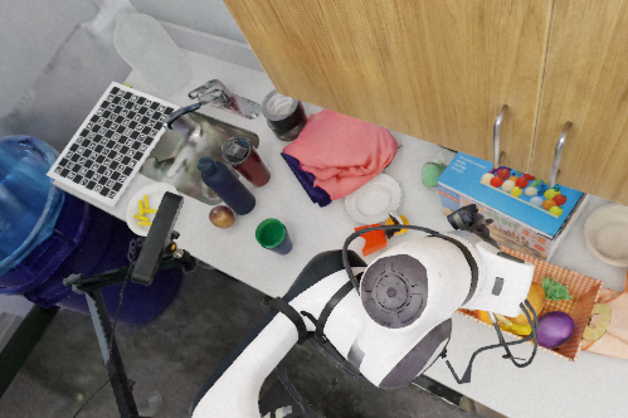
Prompt: In the real world, how wide is the pale grey container at pixel (136, 42) (centimetres)? Round it. Number only.
Response: 15

Prompt: Report the point-to-point distance between the pink folded cloth at pixel (349, 159) and the checkered calibration board at pixel (113, 130). (in centimetres) Round it. Number only.
Response: 87

Prompt: Camera-to-pink folded cloth at pixel (349, 159) range (centimetres)? Round it. Number only.
Response: 132

Prompt: Along the viewing direction, how far away is the checkered calibration board at pixel (113, 130) (centimetres)? Round it. Number only.
Response: 164

